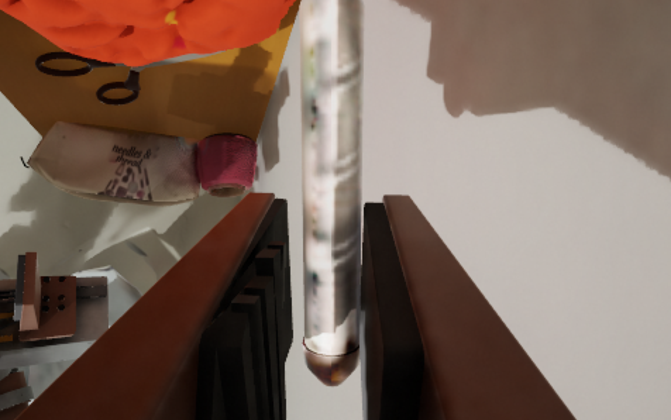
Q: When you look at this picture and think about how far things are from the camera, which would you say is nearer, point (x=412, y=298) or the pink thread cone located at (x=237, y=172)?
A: Point (x=412, y=298).
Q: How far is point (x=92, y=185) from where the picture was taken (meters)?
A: 0.529m.
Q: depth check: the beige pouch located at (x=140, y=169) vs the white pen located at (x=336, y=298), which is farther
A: The beige pouch.
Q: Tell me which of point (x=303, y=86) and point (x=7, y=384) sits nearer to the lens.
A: Point (x=303, y=86).
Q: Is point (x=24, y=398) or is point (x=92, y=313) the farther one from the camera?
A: Point (x=24, y=398).
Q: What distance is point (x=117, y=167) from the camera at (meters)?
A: 0.542m.
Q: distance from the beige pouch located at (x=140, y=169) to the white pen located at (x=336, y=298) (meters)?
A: 0.571m.
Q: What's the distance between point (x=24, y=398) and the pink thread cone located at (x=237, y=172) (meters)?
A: 0.354m.
